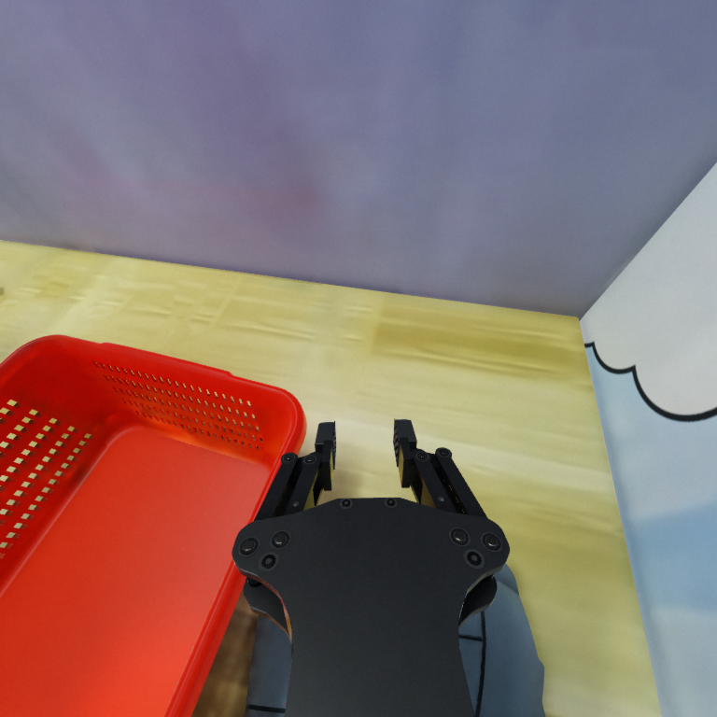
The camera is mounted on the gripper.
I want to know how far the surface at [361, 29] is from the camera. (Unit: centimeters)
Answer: 23.0
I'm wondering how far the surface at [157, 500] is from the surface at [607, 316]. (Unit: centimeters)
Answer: 47.8
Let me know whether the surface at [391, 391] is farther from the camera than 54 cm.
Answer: No
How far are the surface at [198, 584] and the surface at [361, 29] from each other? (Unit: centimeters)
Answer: 43.6
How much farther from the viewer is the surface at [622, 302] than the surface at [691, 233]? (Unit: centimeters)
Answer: 7.1
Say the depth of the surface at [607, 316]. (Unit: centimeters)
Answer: 33.7
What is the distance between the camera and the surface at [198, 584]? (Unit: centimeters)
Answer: 25.7
